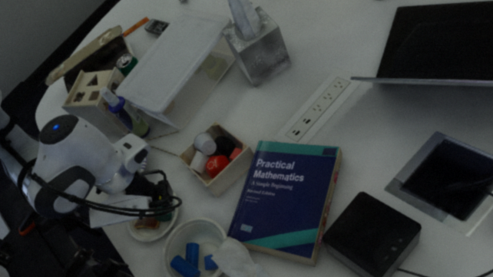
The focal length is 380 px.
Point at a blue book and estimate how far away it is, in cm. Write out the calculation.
Pixel: (279, 175)
Edges: (270, 255), (299, 144)
Apparent size = sqrt((299 - 270)^2 + (255 - 144)^2) = 115 px
Real size ≈ 24.5 cm
Distance = focal length * real size / apparent size = 380 * 24.5 / 115 = 81.0 cm
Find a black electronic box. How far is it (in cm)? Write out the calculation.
Pixel: (367, 242)
Edges: (348, 268), (393, 208)
Apparent size = sqrt((393 - 348)^2 + (268 - 208)^2) = 75 px
Real size ≈ 13.2 cm
Distance = focal length * real size / apparent size = 380 * 13.2 / 75 = 66.9 cm
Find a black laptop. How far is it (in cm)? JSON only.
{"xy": [474, 43], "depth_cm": 80.0}
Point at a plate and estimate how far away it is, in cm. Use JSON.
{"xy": [143, 235], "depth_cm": 93.4}
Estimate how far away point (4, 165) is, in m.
0.708
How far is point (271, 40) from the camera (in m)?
0.925
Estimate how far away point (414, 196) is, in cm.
72.2
